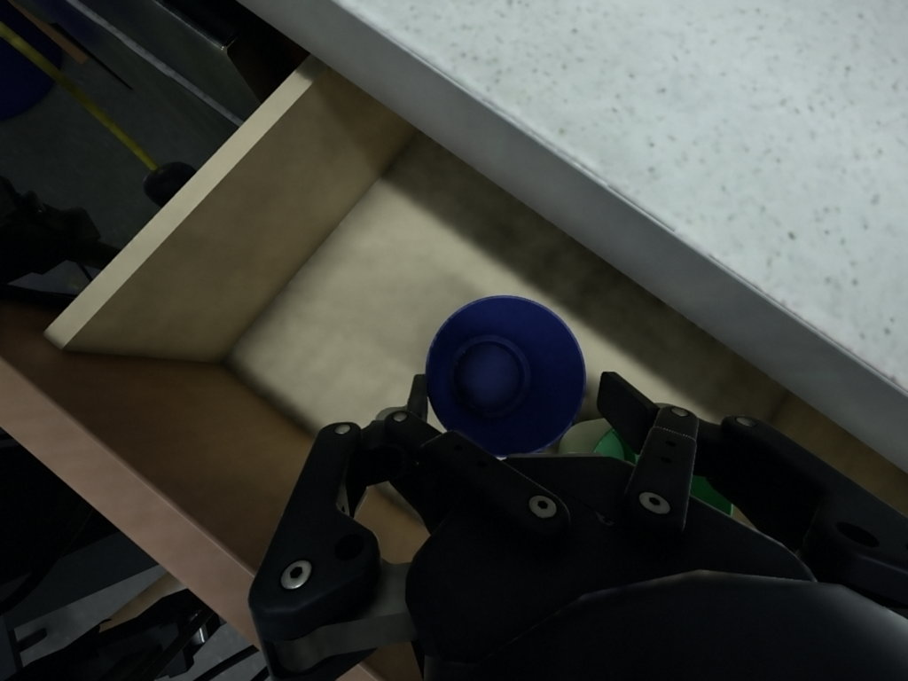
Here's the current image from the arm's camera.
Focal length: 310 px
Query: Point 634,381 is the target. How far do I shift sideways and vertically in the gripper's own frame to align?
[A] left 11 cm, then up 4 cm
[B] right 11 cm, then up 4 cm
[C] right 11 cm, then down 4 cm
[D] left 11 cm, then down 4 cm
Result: [C] right 11 cm, then down 4 cm
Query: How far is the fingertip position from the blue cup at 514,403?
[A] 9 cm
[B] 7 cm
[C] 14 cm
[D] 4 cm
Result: [D] 4 cm
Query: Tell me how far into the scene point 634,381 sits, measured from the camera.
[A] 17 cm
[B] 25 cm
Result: [B] 25 cm
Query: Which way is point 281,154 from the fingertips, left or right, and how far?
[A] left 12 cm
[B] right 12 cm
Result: [A] left 12 cm
